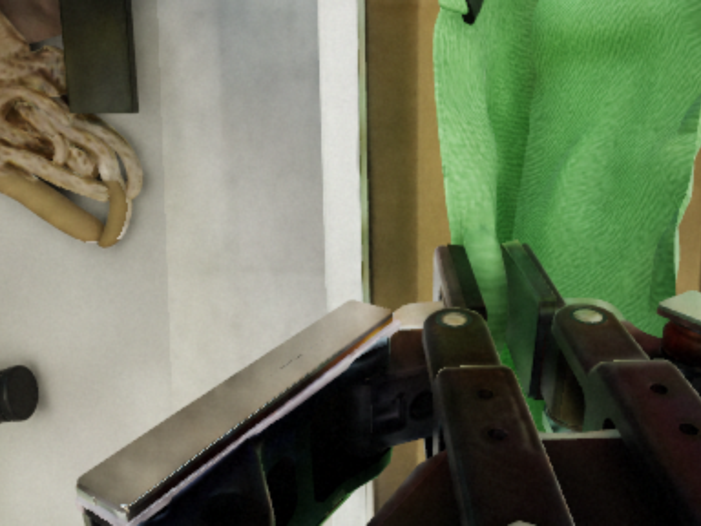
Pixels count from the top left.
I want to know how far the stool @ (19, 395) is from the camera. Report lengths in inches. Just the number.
31.5

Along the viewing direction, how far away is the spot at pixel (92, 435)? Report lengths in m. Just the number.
0.854

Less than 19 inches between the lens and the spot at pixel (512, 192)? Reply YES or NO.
YES.

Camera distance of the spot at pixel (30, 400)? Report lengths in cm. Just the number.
81.8

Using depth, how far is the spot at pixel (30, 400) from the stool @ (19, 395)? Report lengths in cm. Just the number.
2.2

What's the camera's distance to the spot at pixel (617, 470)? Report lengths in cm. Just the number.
9.0

